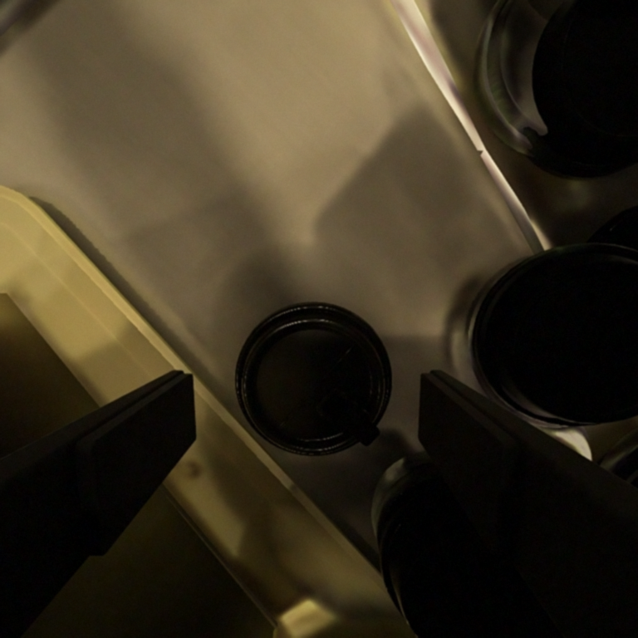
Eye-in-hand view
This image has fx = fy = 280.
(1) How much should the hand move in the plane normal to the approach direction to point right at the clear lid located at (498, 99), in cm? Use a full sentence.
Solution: The sideways and vertical offset from the gripper's axis to the clear lid located at (498, 99) is 9.2cm to the right and 12.9cm up.
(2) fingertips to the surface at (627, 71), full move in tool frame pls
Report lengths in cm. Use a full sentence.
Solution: The arm brings its fingertips to the surface at (627, 71) by translating the gripper 14.0cm to the right, 13.2cm up and 5.0cm forward.
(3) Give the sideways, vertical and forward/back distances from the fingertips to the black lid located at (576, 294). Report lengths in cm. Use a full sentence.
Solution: In the end effector's own frame, reaching the black lid located at (576, 294) takes a move of 11.5cm to the right, 3.4cm up and 3.6cm forward.
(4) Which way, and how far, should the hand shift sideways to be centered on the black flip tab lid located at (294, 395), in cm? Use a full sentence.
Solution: To line the gripper up with the black flip tab lid located at (294, 395), it needs to move 1.0cm to the left.
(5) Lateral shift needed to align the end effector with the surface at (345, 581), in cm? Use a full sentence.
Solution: The TCP must translate sideways to align with the surface at (345, 581), by 2.0cm to the right.
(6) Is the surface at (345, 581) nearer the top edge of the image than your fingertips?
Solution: No.
